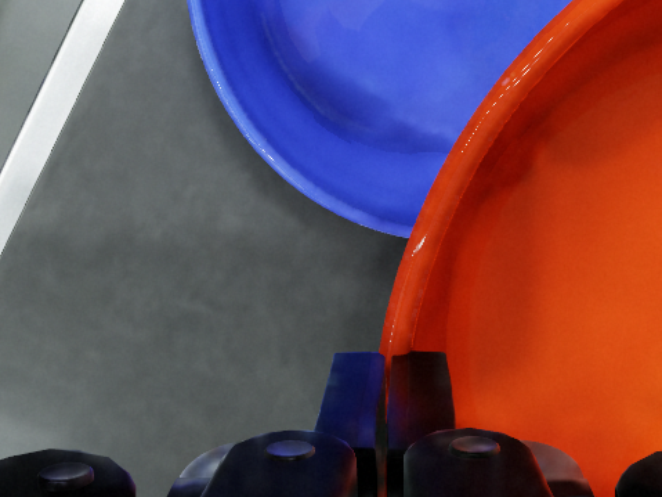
Q1. Estimate how far from the lens the spot at <202, 231> is. [metres]
A1. Approximately 0.328 m.

Q2. Estimate how far from the lens the spot at <185, 357> is. [metres]
A2. Approximately 0.334 m.

Q3. Estimate how far from the lens the spot at <55, 463> is. [metres]
A3. Approximately 0.097 m.

Q4. Estimate how far from the lens the spot at <57, 175> is. [metres]
A4. Approximately 0.319 m.

Q5. Estimate how far from the lens the spot at <444, 152> is. [metres]
A5. Approximately 0.331 m.

